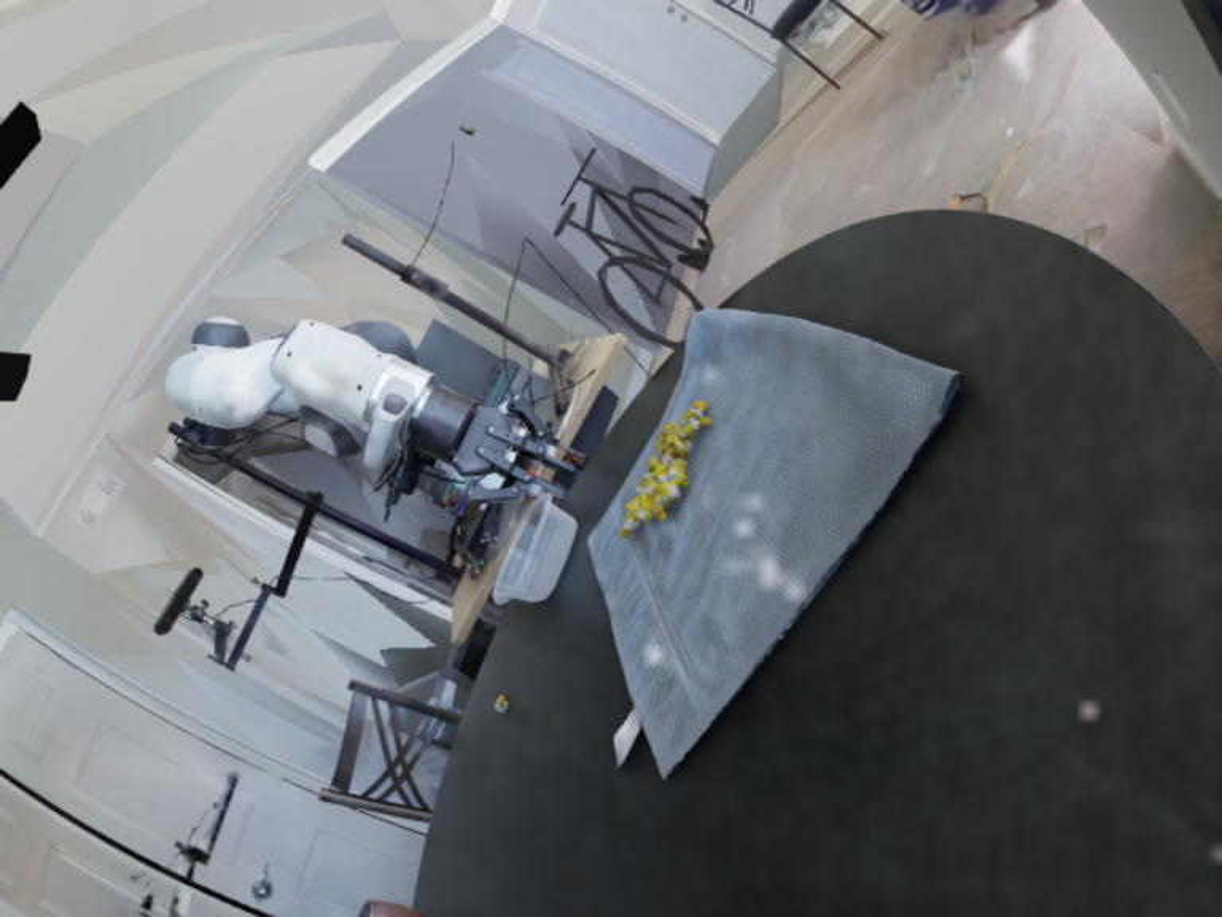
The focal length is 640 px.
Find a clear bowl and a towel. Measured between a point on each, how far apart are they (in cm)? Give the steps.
Clear bowl: at (551, 550), depth ≈ 84.3 cm
Towel: at (778, 483), depth ≈ 45.7 cm
Offset across the image ≈ 22.8 cm
Depth offset = 84.3 - 45.7 = 38.6 cm
Straight-line distance = sqrt(offset across the image^2 + depth offset^2) = sqrt(22.8^2 + 38.6^2) = 44.8 cm
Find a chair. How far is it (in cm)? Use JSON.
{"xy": [361, 694], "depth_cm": 165.7}
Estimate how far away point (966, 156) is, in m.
1.671
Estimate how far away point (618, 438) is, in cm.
91.3
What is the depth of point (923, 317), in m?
0.385
